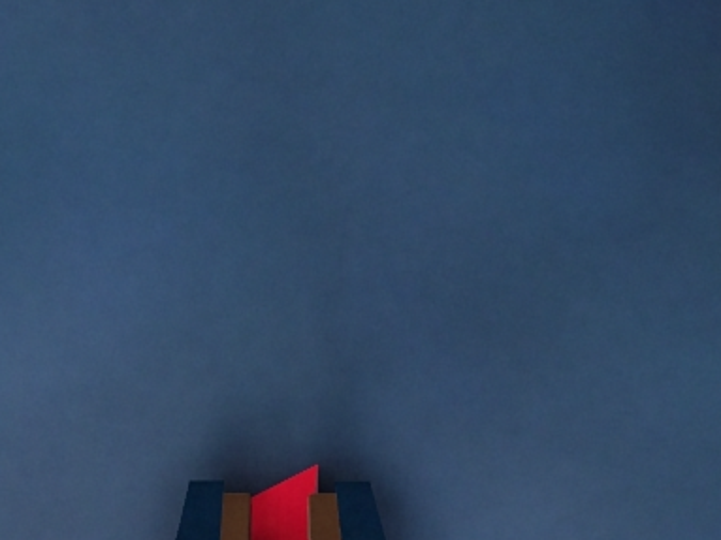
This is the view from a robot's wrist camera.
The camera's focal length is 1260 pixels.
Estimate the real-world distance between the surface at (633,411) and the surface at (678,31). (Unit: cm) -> 4.1cm.
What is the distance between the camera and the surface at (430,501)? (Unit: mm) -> 144mm.
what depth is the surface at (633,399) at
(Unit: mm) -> 141mm.
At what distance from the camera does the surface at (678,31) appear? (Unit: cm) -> 13.0cm.
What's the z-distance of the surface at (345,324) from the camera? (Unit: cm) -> 13.7cm.
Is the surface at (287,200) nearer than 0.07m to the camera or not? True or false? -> False.
